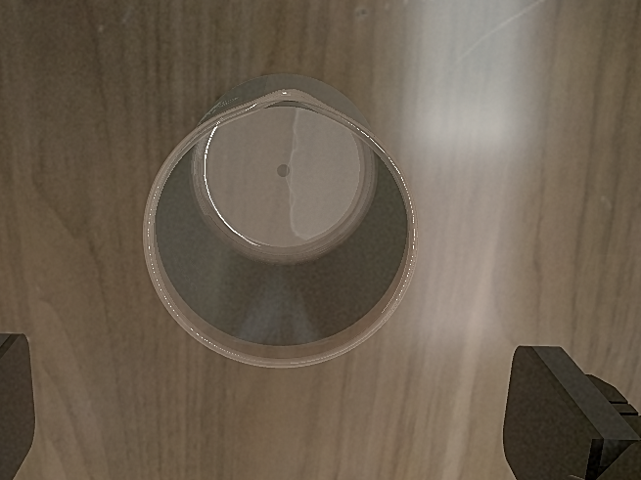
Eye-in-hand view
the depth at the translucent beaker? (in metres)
0.314

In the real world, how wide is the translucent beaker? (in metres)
0.072

